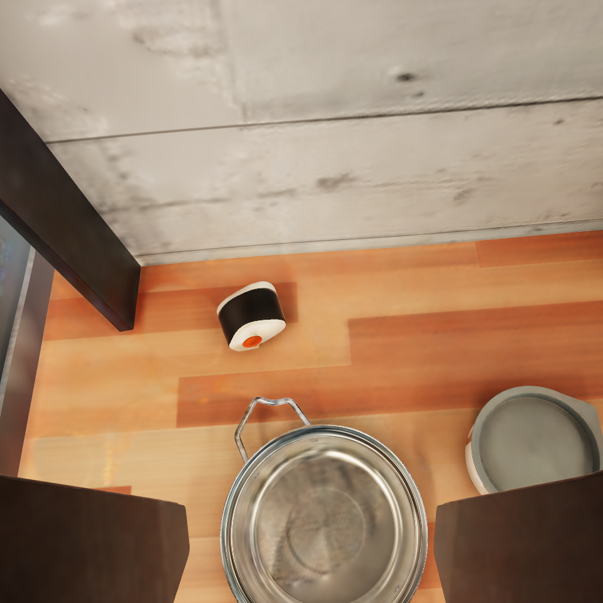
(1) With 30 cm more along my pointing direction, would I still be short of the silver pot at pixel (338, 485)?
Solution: No.
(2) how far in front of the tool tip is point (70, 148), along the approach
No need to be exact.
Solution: 16 cm.
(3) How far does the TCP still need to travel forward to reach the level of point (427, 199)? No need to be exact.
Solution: 21 cm.
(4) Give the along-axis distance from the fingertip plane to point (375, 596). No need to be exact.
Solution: 12 cm.
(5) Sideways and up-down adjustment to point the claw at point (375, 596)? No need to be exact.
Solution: 3 cm to the right and 15 cm down.
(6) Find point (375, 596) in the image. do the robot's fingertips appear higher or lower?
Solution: Higher.
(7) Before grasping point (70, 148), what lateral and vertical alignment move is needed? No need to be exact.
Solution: 11 cm to the left and 7 cm up.
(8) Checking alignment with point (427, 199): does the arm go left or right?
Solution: Right.
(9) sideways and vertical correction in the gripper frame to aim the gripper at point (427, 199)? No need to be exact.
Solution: 6 cm to the right and 4 cm up.
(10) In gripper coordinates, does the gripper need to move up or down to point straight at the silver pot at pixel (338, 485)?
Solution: Down.
